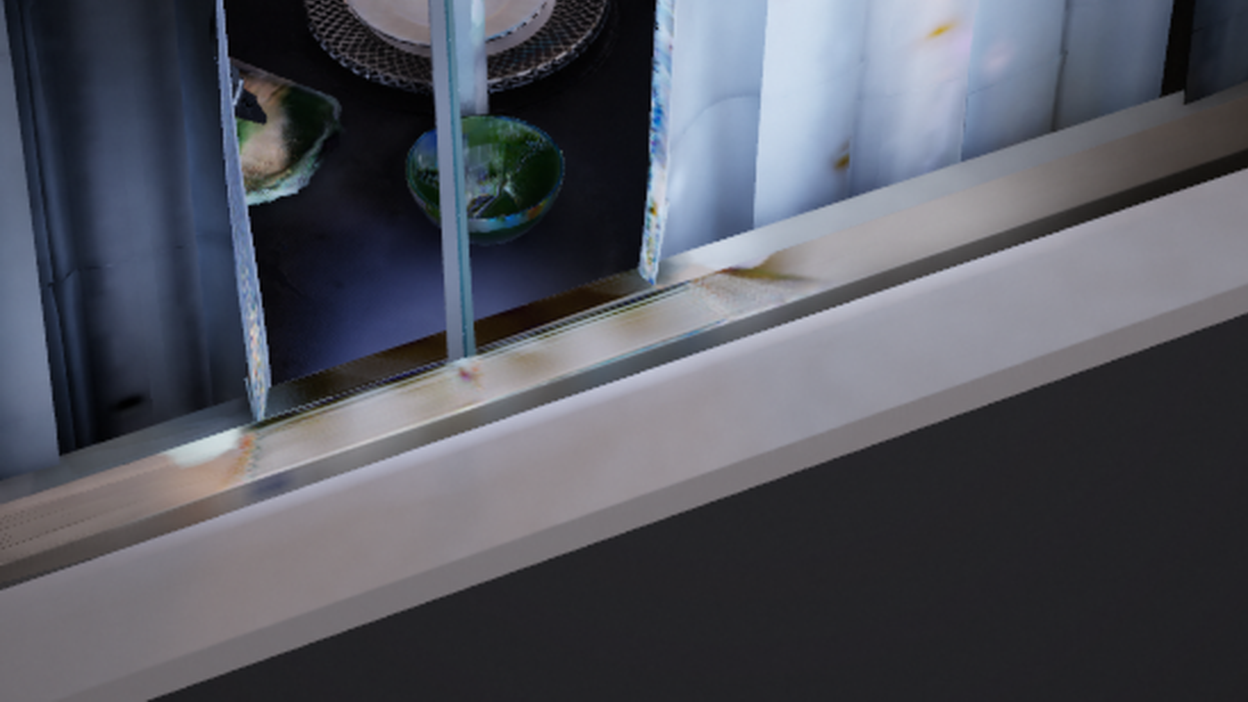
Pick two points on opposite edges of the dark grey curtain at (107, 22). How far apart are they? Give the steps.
Actual span ≈ 11.3 cm
Edge pixels: (23, 31), (175, 16)
Apparent span = sqrt((175 - 23)^2 + (31 - 16)^2) = 153 px
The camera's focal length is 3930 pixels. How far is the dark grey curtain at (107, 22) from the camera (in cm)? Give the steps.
Distance = focal length * actual span / apparent span = 3930 * 11.3 / 153 = 290.3 cm
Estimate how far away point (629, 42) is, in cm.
355.3
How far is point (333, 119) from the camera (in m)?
3.46
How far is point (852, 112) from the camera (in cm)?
319.1
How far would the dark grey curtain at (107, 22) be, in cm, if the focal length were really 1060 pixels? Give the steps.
Distance = focal length * actual span / apparent span = 1060 * 11.3 / 153 = 78.3 cm
